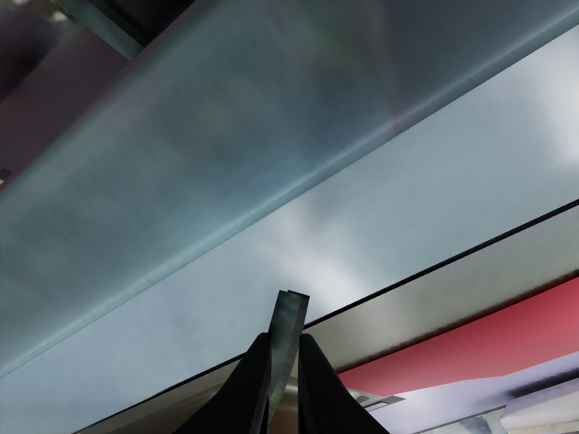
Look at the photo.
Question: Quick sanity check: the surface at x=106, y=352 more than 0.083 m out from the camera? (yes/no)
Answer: Yes.

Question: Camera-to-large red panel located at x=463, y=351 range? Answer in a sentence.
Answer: I'd say 0.27 m.

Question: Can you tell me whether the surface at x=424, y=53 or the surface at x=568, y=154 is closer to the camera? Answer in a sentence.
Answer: That's the surface at x=424, y=53.

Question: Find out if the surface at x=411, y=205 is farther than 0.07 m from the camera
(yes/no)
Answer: Yes.

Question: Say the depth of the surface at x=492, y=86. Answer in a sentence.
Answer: It's roughly 0.10 m from the lens.

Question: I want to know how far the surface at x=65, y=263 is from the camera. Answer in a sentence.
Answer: Its depth is about 0.14 m.

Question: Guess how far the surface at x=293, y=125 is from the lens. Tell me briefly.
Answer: Maybe 0.11 m.

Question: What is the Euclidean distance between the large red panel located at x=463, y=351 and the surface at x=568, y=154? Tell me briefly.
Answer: About 0.18 m apart.

